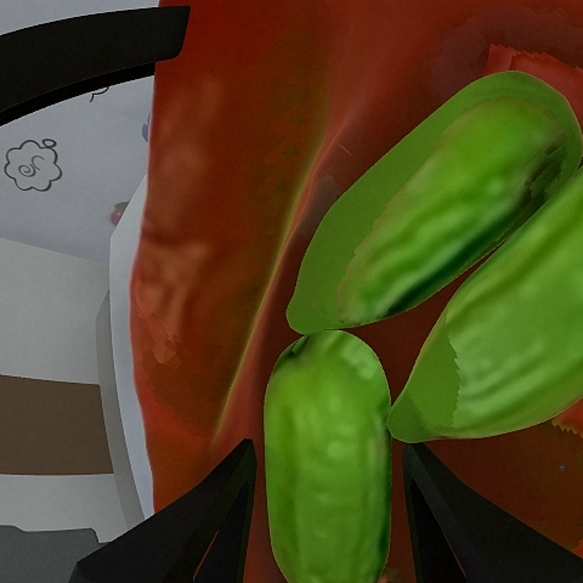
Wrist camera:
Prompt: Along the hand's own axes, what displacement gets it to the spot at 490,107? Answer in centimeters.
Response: 4.4 centimeters to the right, 11.0 centimeters up, 0.9 centimeters forward.

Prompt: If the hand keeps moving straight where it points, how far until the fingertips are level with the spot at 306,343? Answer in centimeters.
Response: 1.8 centimeters.

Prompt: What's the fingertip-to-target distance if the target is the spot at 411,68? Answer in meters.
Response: 0.143 meters.

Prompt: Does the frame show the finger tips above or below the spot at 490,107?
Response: Below.

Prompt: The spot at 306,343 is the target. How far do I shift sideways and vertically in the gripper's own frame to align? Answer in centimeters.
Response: 0.7 centimeters to the left, 3.4 centimeters up.

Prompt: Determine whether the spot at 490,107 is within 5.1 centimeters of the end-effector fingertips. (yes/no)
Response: No.

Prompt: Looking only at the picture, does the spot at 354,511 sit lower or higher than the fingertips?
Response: Lower.

